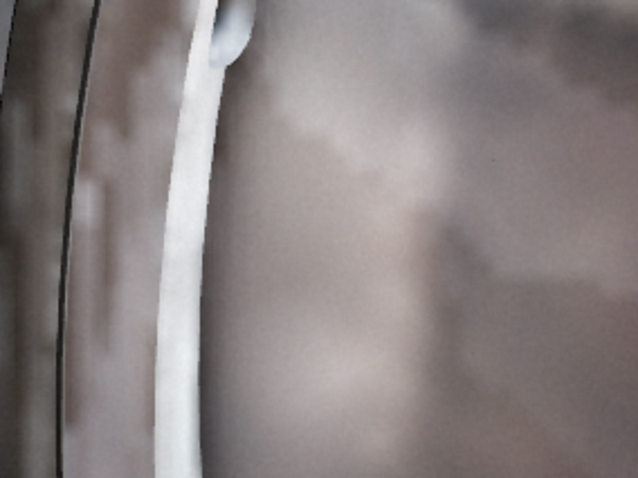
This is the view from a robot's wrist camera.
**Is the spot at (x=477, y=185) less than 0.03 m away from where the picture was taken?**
No.

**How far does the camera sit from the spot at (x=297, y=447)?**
Looks like 0.082 m.

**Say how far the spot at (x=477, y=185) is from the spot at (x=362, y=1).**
0.011 m

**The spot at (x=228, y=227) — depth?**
It's roughly 0.081 m from the lens.

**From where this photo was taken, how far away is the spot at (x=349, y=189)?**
The spot at (x=349, y=189) sits about 0.080 m away.

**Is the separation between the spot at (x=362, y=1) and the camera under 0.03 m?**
No.

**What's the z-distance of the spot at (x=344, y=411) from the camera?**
It's roughly 0.082 m from the lens.

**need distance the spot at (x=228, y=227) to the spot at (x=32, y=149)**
The distance is about 0.017 m.

